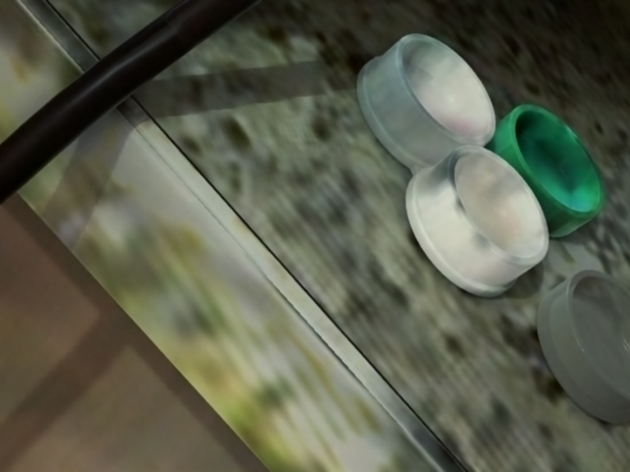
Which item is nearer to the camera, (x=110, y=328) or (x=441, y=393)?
(x=441, y=393)

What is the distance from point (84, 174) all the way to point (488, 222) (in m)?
0.09

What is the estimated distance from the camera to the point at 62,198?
0.789ft

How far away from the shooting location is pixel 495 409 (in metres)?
0.25

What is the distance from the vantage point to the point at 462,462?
234 mm

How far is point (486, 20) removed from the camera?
33.3 cm

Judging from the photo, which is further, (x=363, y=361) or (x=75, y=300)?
(x=75, y=300)

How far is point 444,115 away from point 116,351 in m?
0.10

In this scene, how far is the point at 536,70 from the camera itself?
1.105ft

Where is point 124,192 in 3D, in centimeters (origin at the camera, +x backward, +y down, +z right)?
(-23.3, -0.8, -3.5)

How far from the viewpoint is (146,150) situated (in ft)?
0.74

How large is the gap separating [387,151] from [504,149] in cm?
3.2

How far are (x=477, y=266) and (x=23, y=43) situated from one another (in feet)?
0.33

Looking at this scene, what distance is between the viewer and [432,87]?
28.7 cm

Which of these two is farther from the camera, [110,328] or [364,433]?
[110,328]

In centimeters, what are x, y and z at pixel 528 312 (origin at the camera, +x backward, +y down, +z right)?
(-27.4, 1.7, 4.7)

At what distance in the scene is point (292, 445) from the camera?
244mm
